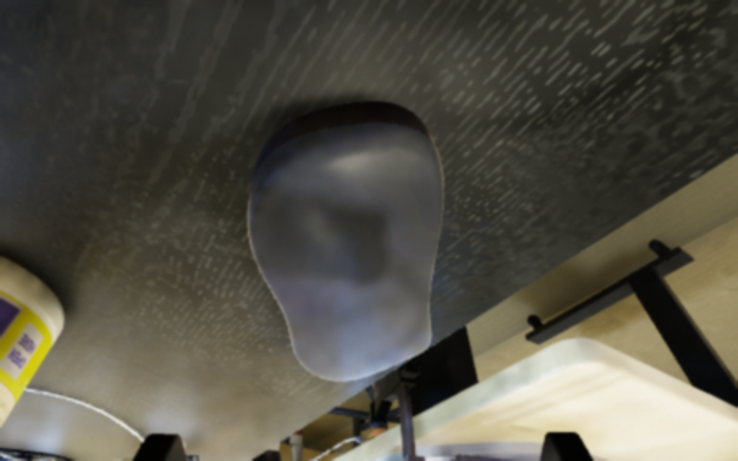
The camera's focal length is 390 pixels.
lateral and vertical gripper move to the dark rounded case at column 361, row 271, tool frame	Left: 0.2 cm, up: 1.5 cm
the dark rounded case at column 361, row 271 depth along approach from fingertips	5.7 cm
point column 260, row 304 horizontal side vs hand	Left
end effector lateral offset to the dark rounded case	Left: 0.2 cm
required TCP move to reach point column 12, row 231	Left: 17.9 cm, up: 1.5 cm, forward: 10.2 cm
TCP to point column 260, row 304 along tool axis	12.9 cm
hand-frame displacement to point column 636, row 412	Right: 21.2 cm, down: 15.8 cm, forward: 15.2 cm
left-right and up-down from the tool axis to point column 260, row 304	Left: 6.7 cm, down: 4.5 cm
